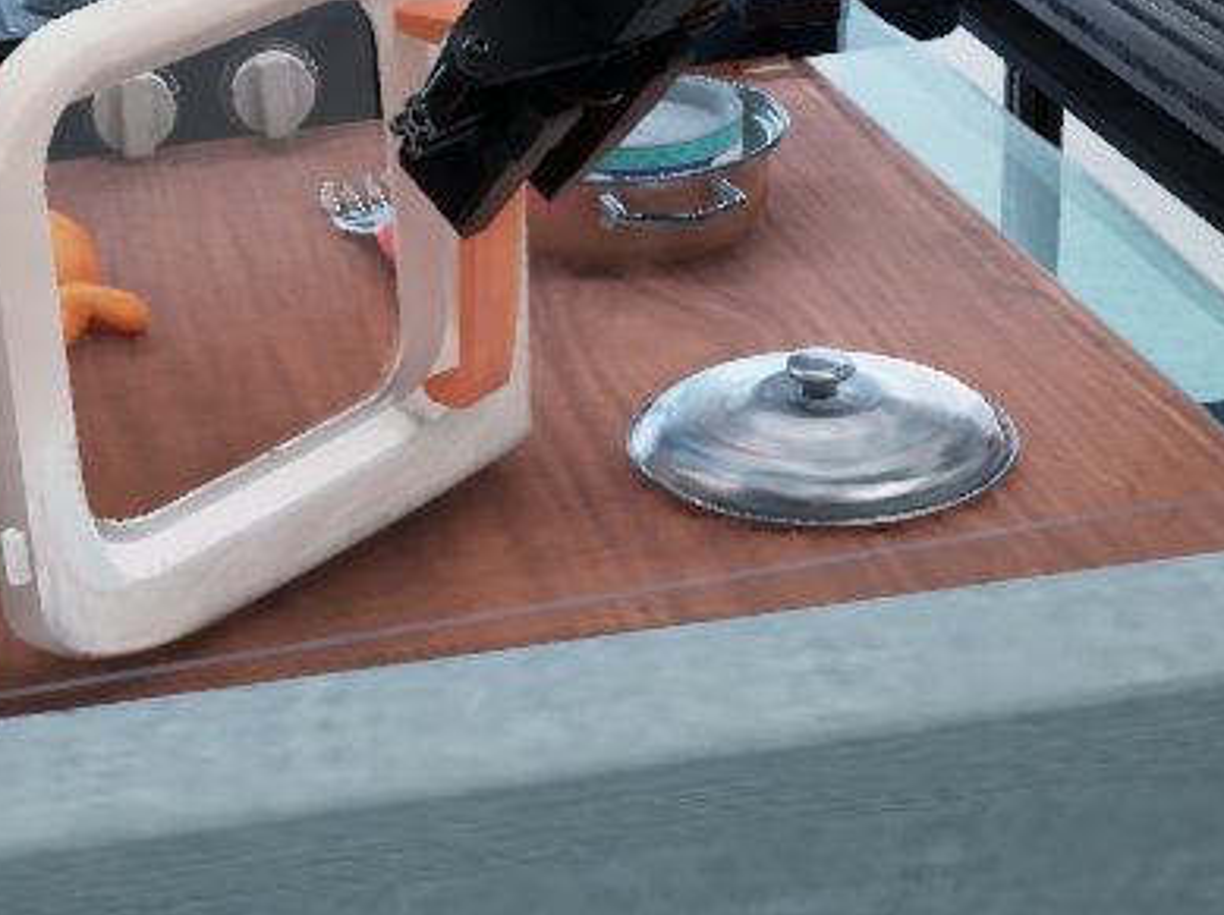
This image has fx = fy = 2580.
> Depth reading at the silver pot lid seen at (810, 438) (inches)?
approximately 24.4 in
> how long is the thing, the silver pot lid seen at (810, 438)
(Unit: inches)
approximately 3.7 in
